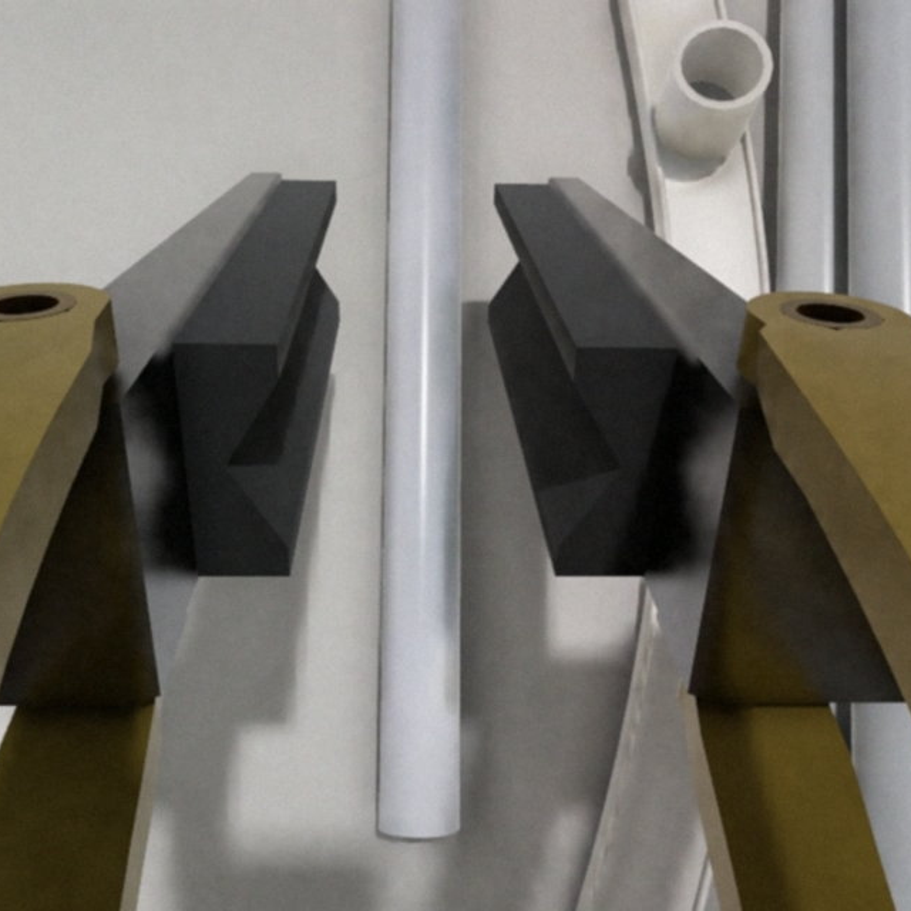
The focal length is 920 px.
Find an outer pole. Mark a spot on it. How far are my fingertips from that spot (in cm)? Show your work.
Where the fingertips would meet: at (415, 256), depth ≈ 13.0 cm
Outer pole: at (426, 60), depth ≈ 15.0 cm
Ahead = object depth - fingertip depth = 15.0 - 13.0 = 2.0 cm
Right of the fingertips ≈ 0.2 cm
Down from the fingertips ≈ -3.6 cm
Straight-line distance = sqrt(ahead^2 + right^2 + down^2) = sqrt(2.0^2 + 0.2^2 + (-3.6)^2) = 4.1 cm
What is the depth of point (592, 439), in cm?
8.0
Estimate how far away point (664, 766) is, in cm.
13.4
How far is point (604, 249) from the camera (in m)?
0.093
